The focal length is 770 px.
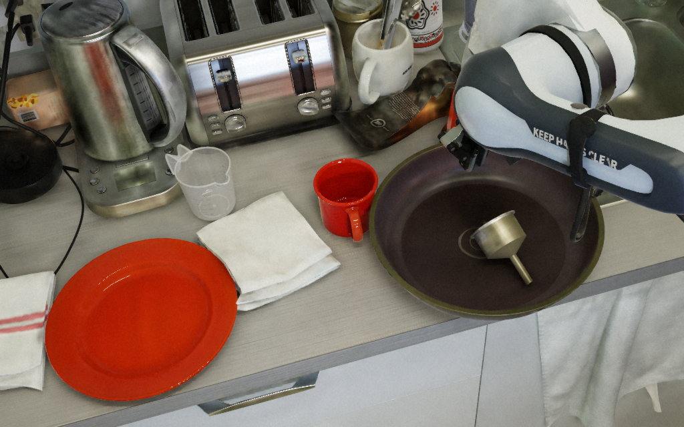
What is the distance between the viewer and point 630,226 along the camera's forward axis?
1.096 meters

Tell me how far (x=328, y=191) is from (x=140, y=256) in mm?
287

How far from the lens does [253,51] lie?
1.156m

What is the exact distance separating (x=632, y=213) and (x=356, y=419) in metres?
0.523

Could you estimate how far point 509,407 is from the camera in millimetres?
1342

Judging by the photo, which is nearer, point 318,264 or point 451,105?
point 318,264

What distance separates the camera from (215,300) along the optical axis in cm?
104.8

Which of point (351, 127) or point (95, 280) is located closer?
point (95, 280)

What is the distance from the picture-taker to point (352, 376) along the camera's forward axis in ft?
3.672

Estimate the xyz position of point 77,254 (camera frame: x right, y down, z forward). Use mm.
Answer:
(-391, 61, 1141)

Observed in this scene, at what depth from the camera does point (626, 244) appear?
1076 mm

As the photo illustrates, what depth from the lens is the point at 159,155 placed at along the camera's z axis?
4.028 feet

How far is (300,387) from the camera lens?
3.449 feet

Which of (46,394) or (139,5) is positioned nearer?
(46,394)

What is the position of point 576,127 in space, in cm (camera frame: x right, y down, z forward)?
(18.9, -7.0, 62.3)

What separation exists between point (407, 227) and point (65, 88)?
54.2 cm

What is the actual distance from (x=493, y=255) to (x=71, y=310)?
1.893ft
